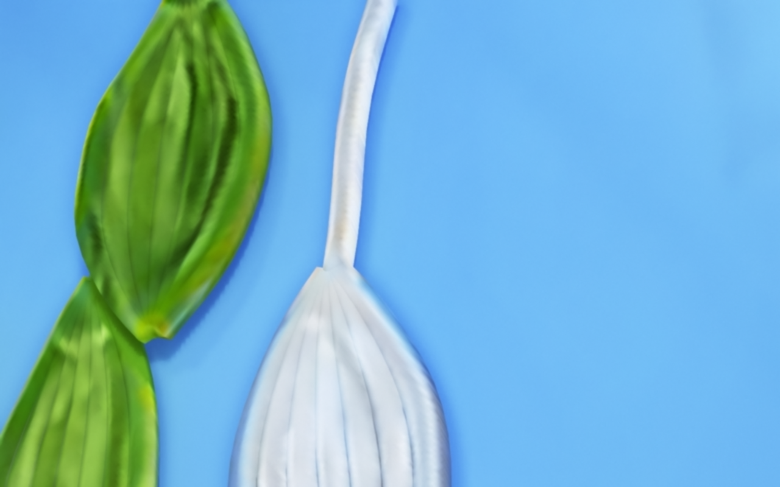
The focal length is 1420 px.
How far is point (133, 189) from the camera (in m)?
0.293
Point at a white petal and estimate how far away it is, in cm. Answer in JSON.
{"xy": [352, 410], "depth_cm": 25.7}
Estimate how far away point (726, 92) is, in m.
0.253
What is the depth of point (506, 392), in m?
0.253
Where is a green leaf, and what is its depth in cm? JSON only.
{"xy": [165, 156], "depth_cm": 29.3}
